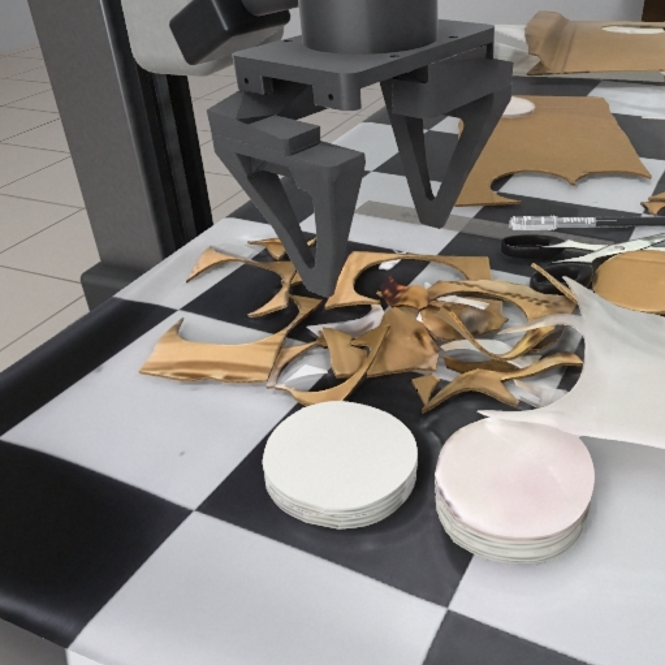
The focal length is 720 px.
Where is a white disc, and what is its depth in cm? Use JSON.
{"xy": [383, 458], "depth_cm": 34.1}
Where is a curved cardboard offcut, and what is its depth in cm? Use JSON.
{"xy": [215, 257], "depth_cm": 54.0}
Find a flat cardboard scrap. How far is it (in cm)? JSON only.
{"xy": [398, 357], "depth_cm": 43.3}
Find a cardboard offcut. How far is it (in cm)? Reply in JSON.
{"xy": [175, 358], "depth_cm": 43.2}
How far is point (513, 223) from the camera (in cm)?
56.8
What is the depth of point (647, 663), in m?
0.27
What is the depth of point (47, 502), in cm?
34.3
